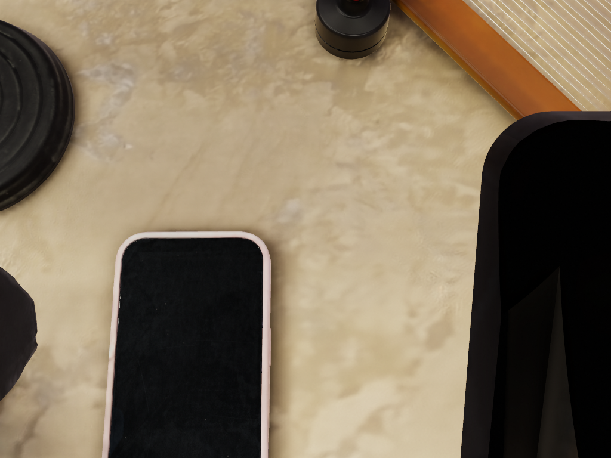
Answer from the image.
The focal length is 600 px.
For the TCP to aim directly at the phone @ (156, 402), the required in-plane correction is 2.5 inches left and 4.8 inches down.
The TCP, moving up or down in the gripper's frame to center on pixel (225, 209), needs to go 1.7 inches down.
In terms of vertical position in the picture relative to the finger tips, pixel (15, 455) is further down.
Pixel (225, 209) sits 8.3 inches from the gripper's fingertips.
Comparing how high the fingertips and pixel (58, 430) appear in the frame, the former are higher.
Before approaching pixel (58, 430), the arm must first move 4.5 inches left and 5.5 inches down.
